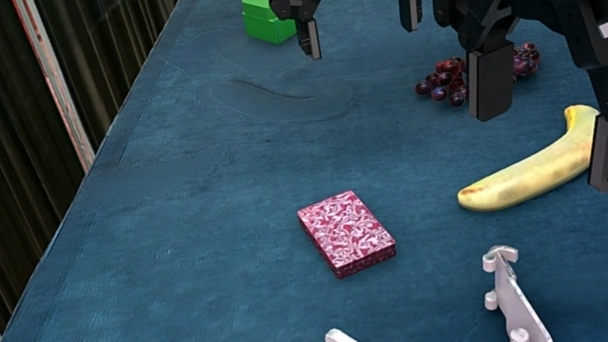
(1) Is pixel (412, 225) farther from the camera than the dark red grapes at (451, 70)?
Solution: no
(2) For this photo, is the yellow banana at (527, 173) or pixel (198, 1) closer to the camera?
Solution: the yellow banana at (527, 173)
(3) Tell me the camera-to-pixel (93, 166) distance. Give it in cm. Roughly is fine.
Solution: ~85 cm
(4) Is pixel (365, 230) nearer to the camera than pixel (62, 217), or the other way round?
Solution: pixel (365, 230)
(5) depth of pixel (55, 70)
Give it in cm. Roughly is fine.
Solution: ~146 cm
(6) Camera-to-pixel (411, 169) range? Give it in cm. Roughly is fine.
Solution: ~75 cm
